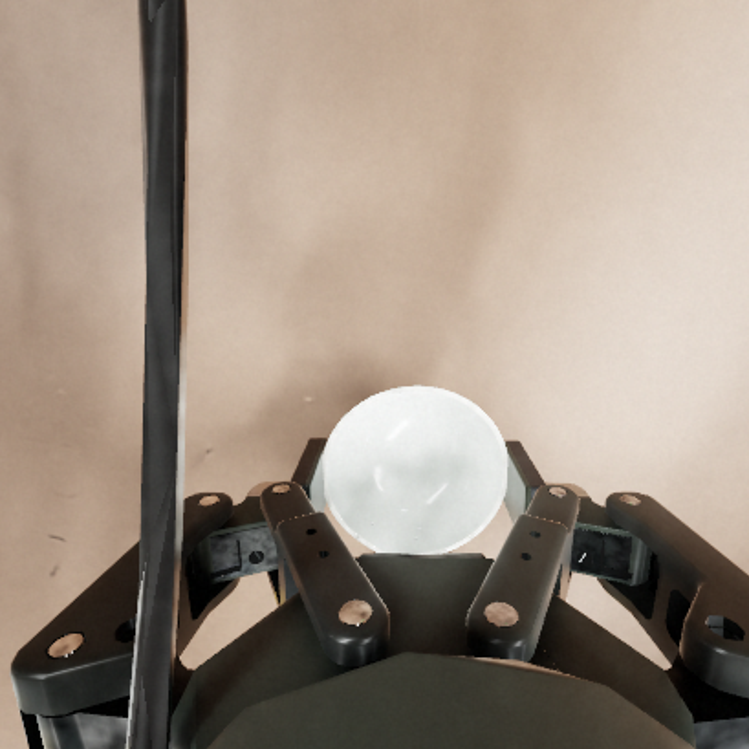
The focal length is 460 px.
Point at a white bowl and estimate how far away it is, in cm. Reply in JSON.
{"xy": [423, 491], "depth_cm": 18.7}
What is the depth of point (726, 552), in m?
0.231
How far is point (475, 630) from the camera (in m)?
0.079
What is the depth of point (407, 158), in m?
0.183
